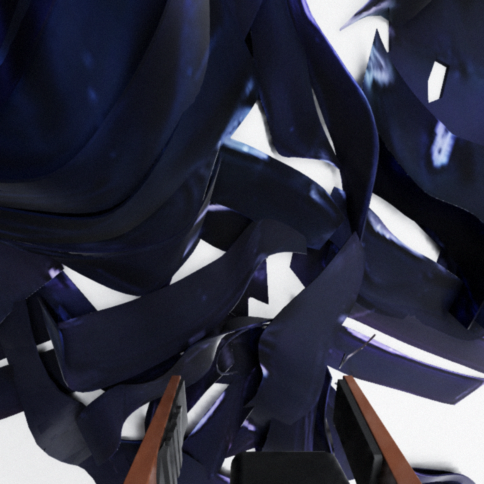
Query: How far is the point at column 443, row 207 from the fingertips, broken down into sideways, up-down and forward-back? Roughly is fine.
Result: right 16 centimetres / up 8 centimetres / forward 12 centimetres
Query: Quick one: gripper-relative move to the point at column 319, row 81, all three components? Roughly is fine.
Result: right 5 centimetres / up 18 centimetres / forward 13 centimetres
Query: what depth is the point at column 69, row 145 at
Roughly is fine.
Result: 11 centimetres
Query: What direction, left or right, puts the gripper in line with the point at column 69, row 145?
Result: left
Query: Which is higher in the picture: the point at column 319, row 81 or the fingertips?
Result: the point at column 319, row 81
